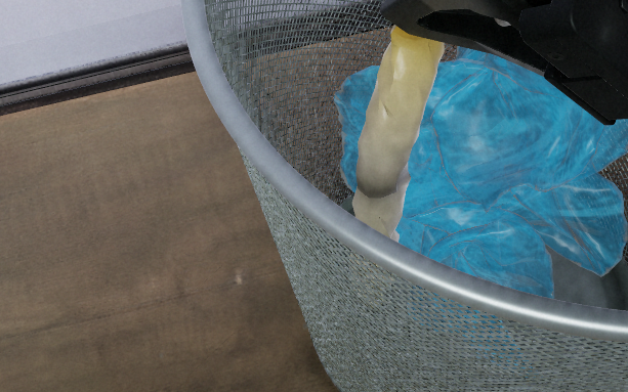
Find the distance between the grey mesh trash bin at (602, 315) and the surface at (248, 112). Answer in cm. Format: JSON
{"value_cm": 17.0}
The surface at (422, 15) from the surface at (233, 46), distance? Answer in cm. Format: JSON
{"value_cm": 7.5}
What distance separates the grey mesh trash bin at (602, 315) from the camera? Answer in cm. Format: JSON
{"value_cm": 17.2}
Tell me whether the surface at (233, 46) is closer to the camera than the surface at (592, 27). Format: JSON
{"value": false}
